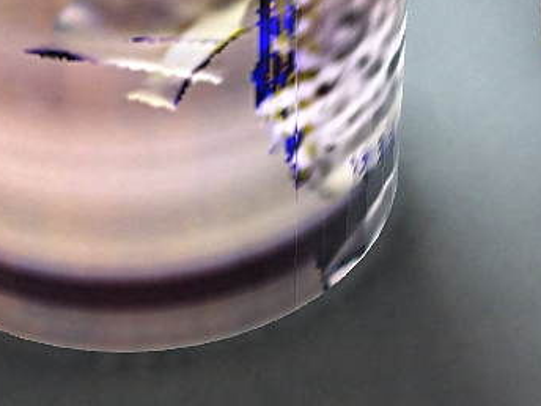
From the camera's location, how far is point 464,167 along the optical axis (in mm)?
610

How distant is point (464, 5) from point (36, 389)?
4.54 inches

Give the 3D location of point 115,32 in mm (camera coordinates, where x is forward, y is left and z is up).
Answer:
(530, 22, 24)

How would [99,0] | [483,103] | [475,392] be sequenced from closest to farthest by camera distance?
[99,0]
[475,392]
[483,103]

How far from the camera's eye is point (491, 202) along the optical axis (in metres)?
0.604

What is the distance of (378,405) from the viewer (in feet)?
1.870

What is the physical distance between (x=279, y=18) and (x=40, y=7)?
0.116 ft

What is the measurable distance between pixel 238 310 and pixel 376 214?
30 mm

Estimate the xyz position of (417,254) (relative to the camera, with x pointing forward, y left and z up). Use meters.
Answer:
(0.595, -0.024, -0.008)

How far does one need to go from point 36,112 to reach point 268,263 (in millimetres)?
50

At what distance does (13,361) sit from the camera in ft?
1.898

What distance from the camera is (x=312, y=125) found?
0.558 m

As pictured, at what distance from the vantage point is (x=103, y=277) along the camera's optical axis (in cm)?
56.6

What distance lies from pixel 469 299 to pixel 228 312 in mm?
40

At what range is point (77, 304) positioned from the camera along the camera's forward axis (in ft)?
1.873

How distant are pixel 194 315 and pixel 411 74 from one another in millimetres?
76

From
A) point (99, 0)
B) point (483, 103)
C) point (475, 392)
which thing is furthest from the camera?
point (483, 103)

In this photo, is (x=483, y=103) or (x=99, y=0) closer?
(x=99, y=0)

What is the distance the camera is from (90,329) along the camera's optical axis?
57.4cm

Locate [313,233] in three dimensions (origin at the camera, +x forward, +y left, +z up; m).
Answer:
(0.575, -0.007, -0.005)

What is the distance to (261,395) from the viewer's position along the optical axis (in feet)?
1.877
